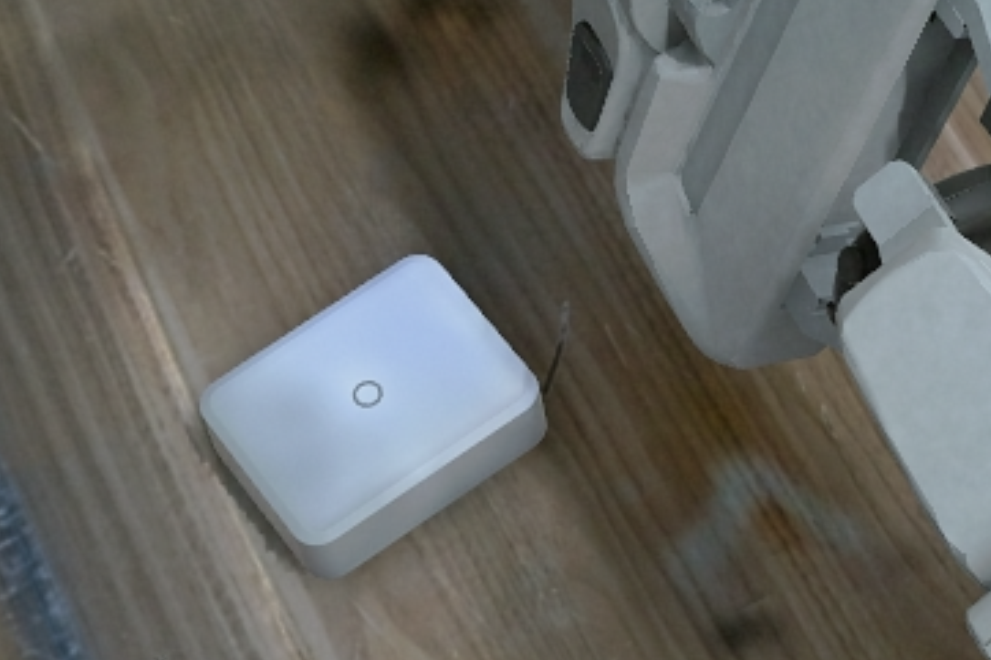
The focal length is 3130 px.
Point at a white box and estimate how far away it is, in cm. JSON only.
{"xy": [387, 387], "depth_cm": 106.5}
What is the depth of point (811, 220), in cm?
86.2
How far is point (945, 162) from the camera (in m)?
1.13
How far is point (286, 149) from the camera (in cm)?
115.6
